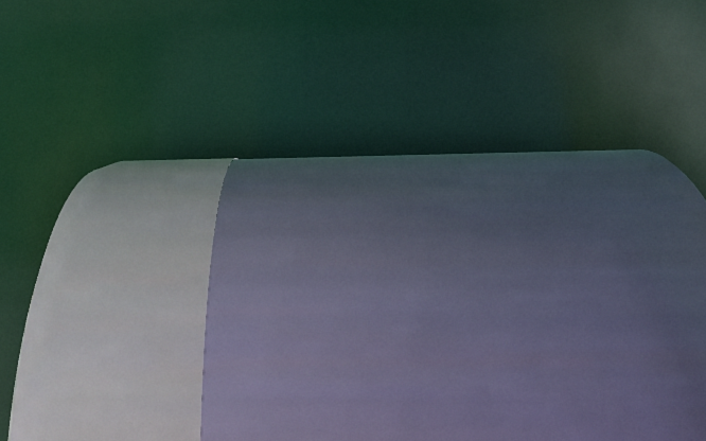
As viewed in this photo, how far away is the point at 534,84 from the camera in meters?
0.109

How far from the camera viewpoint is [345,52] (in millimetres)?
107

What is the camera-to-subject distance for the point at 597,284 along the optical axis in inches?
2.71

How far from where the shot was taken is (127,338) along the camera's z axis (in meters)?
0.066

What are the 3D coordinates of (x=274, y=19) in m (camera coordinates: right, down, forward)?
(-0.009, -0.023, 0.105)

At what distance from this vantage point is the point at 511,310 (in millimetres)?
67

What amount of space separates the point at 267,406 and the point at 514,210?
26 mm

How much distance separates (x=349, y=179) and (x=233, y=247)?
1.3 cm

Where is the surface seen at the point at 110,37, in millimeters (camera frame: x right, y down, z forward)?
(-28, -21, 105)

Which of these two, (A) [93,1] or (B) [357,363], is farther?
(A) [93,1]

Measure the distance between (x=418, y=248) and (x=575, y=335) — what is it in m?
0.013

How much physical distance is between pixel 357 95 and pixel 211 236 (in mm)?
42

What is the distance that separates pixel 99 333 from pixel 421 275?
0.024 meters

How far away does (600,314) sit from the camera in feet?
0.220

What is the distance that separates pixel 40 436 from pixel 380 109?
60mm

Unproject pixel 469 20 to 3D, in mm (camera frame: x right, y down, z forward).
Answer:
(13, -23, 106)

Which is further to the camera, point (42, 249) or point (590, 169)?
point (42, 249)

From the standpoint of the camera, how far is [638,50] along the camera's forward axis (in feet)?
0.354

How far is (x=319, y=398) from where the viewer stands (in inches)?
2.51

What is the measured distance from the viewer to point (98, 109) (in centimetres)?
10.9
